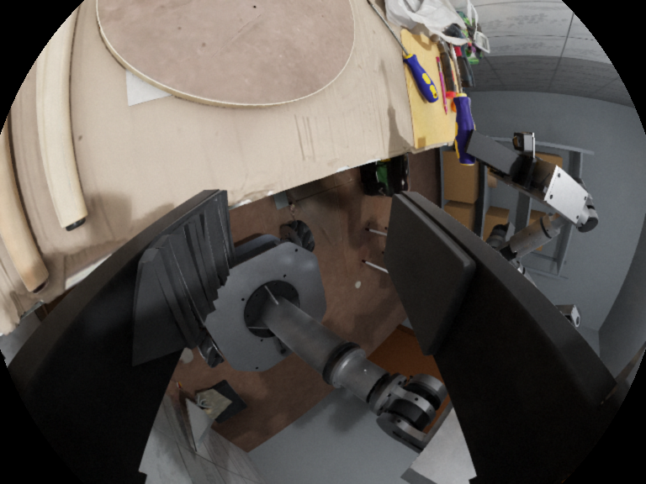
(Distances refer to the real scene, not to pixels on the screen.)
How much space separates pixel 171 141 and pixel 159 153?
0.041 ft

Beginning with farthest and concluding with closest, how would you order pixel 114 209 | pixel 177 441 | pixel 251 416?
pixel 251 416
pixel 177 441
pixel 114 209

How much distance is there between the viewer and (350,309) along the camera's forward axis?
176.7cm

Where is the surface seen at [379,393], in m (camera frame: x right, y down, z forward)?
(0.130, 0.348, 0.449)

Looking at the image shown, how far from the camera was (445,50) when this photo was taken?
1.190 ft

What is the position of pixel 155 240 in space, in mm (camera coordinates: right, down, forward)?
(-34, 0, 39)

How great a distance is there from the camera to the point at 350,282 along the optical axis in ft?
5.53

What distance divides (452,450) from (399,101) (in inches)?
24.36

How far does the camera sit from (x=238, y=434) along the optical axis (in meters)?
1.27

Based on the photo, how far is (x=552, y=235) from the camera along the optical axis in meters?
0.30

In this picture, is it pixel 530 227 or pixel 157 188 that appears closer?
pixel 157 188

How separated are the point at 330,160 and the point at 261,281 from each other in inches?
26.06

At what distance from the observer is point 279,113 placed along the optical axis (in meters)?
0.19

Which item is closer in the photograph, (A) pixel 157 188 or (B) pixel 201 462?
(A) pixel 157 188

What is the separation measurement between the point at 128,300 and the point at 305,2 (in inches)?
11.64

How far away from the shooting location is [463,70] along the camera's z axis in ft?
1.45

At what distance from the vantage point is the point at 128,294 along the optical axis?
0.03 metres
